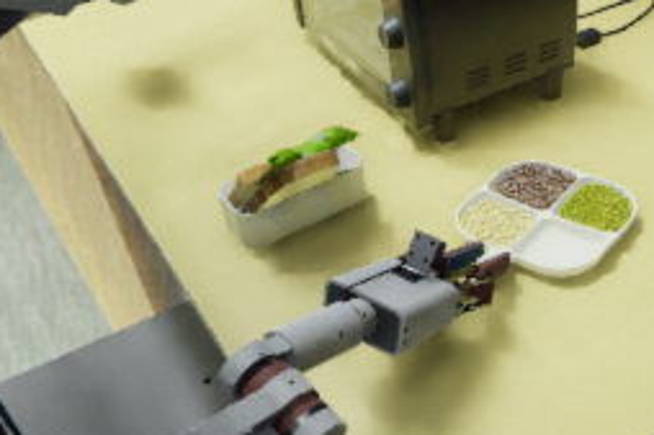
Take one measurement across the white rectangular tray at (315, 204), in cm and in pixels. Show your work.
Actual size ≈ 16.3 cm
Edge pixels: (224, 220), (365, 177)
Size in the image = √((365 − 224)² + (220 − 177)²) = 147 px
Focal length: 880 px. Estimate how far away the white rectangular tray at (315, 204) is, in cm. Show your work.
Distance = focal length × actual size / size in the image = 880 × 16.3 / 147 = 97.6 cm
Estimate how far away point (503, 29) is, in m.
1.020
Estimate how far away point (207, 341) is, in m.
1.364
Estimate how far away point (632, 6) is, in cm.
128.4
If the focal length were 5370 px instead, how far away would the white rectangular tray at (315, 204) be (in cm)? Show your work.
Distance = focal length × actual size / size in the image = 5370 × 16.3 / 147 = 595.4 cm
